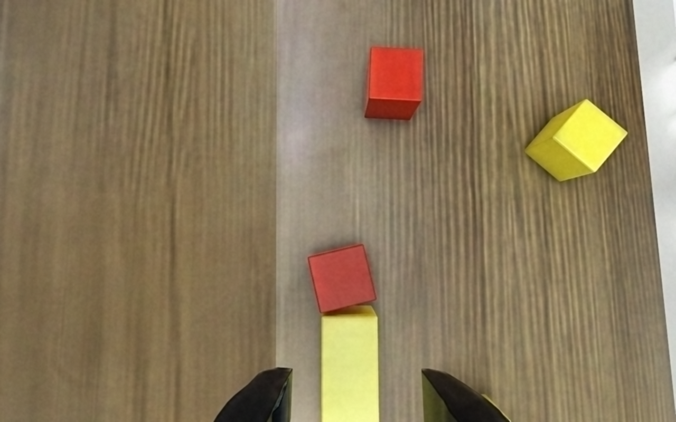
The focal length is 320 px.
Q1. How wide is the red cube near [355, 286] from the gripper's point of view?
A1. 1.1 inches, roughly.

